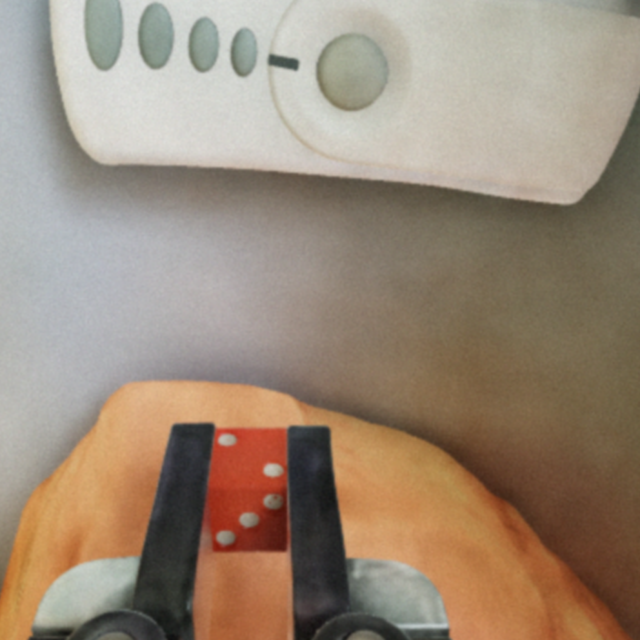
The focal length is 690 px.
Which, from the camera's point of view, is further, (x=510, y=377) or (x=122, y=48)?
(x=510, y=377)

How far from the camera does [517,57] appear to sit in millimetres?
148

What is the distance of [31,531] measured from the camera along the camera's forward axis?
195 mm

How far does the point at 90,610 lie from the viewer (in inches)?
3.13

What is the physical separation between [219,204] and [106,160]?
0.041 metres

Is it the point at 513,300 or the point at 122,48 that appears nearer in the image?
the point at 122,48

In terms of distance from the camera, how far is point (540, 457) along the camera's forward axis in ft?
0.793

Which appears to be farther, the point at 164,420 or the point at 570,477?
the point at 570,477

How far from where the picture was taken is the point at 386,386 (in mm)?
225

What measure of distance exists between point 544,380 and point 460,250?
5.6 cm

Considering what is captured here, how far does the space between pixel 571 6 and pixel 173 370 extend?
0.477 feet

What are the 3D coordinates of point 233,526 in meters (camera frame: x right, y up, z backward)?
(-0.013, -0.031, -0.102)

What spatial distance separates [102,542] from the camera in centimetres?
15.0

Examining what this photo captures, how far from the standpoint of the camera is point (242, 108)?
149mm

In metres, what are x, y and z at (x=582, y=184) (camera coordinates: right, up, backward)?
(0.062, 0.032, -0.168)

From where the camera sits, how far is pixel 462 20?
0.142 metres

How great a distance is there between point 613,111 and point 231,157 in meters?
0.086
